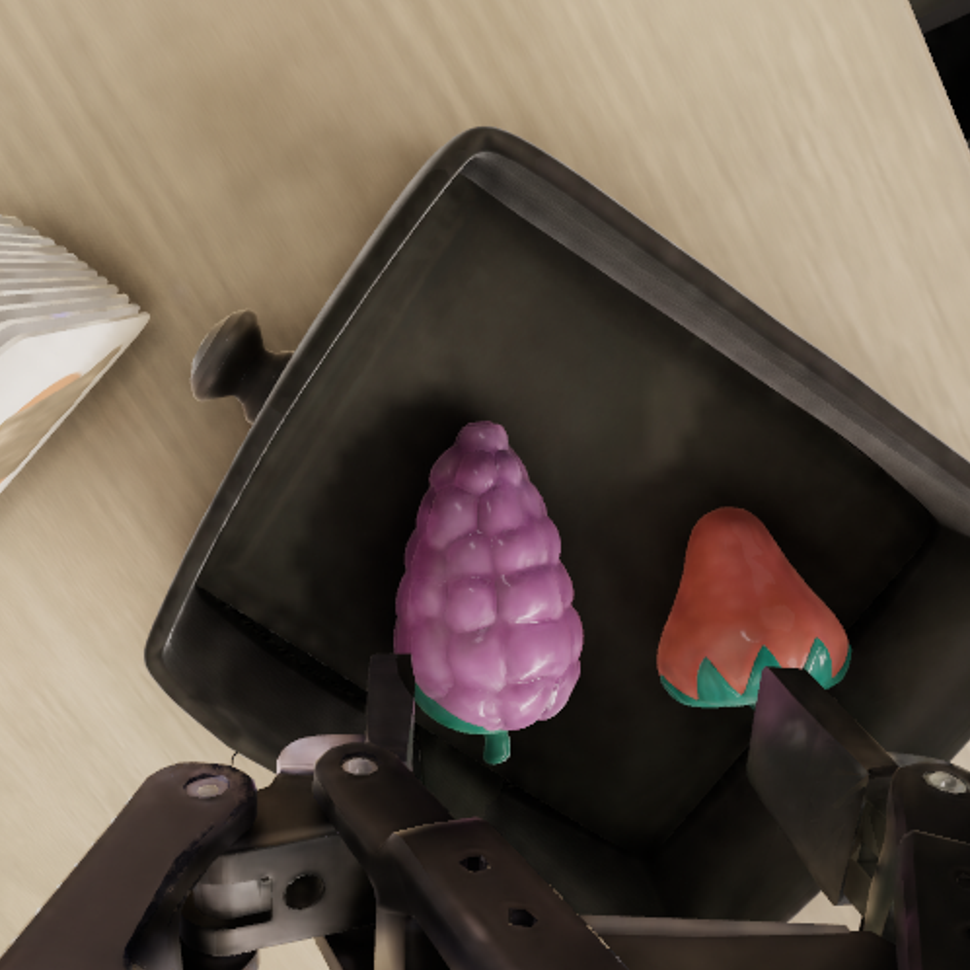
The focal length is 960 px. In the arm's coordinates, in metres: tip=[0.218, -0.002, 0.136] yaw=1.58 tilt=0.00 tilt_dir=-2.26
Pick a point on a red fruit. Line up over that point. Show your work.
Red fruit: pixel (760, 602)
Spot straight below the gripper: (534, 594)
Offset right in the image: about 0.054 m
Offset up in the image: about -0.001 m
Image right, in the arm's axes = (cos(yaw), sin(yaw)) = (cos(1.58), sin(1.58)) = (-0.009, 1.000)
Image up, in the arm's axes = (-sin(yaw), cos(yaw)) = (-1.000, -0.009)
Move = offset right * image right + offset up * image up = 0.054 * (-0.009, 1.000) + (-0.001) * (-1.000, -0.009) = (0.001, 0.054) m
New position = tip + move = (0.218, -0.002) + (0.001, 0.054) = (0.219, 0.052) m
Length of the move = sqrt(0.001^2 + 0.054^2) = 0.054 m
Lined up before the move (within 0.02 m)? 0.054 >= 0.02, so no
